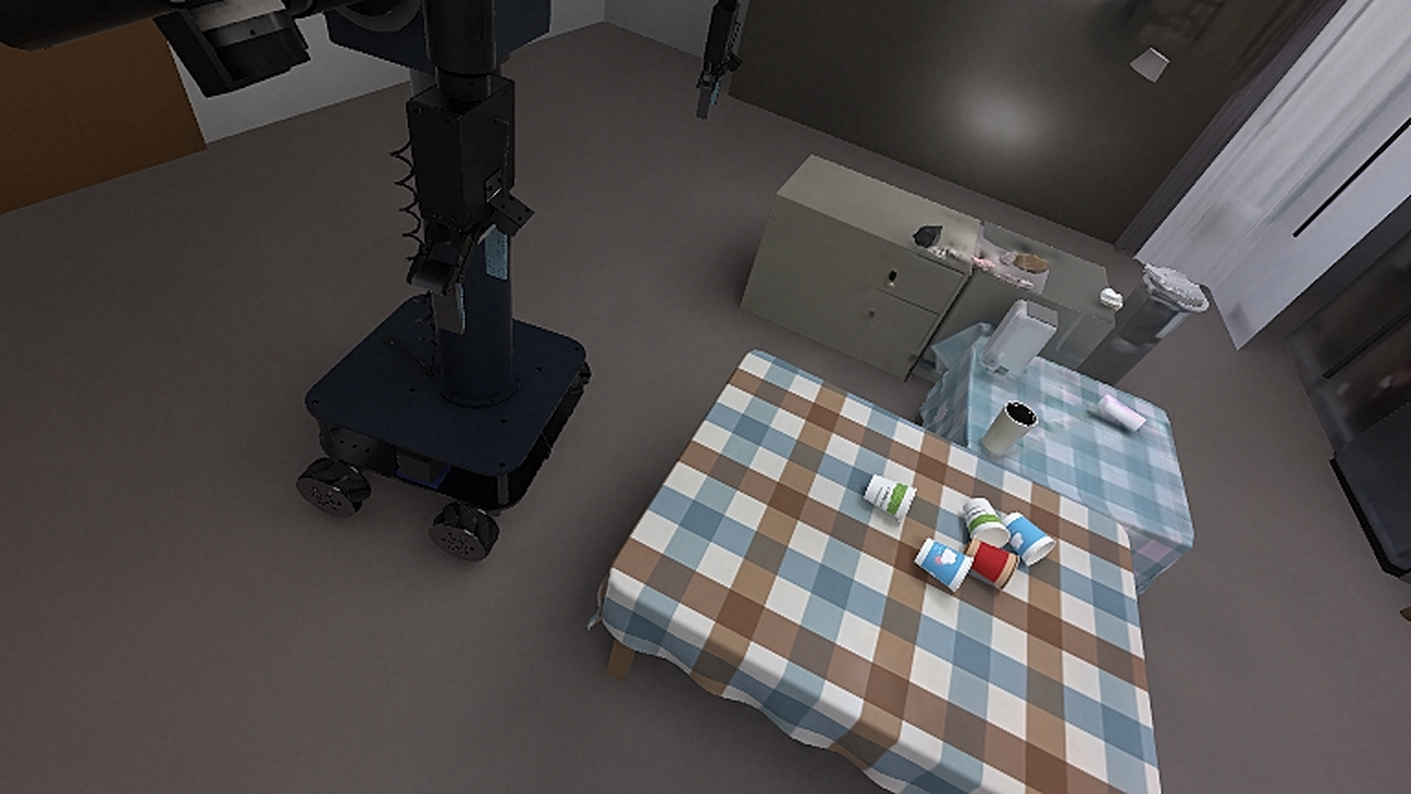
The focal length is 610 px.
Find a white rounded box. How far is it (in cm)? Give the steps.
Location: (1038, 326)
Edges: (993, 369), (1043, 307)
Span in the image = sqrt((1043 - 993)**2 + (369 - 307)**2) = 80 px
Actual span ~ 20.9 cm
Depth = focal length * actual span / span in the image = 610 * 20.9 / 80 = 159.4 cm
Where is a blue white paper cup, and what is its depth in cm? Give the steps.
Location: (1027, 543)
Edges: (1006, 518), (1045, 556)
Span in the image = sqrt((1045 - 1006)**2 + (556 - 518)**2) = 54 px
Actual span ~ 10.5 cm
Depth = focal length * actual span / span in the image = 610 * 10.5 / 54 = 118.6 cm
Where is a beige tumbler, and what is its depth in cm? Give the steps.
Location: (1016, 425)
Edges: (985, 450), (1028, 406)
Span in the image = sqrt((1028 - 985)**2 + (450 - 406)**2) = 62 px
Actual span ~ 14.4 cm
Depth = focal length * actual span / span in the image = 610 * 14.4 / 62 = 141.7 cm
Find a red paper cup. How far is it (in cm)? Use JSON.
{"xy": [1000, 568], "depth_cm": 109.0}
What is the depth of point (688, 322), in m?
2.187
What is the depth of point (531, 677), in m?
1.261
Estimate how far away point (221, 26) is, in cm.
53.7
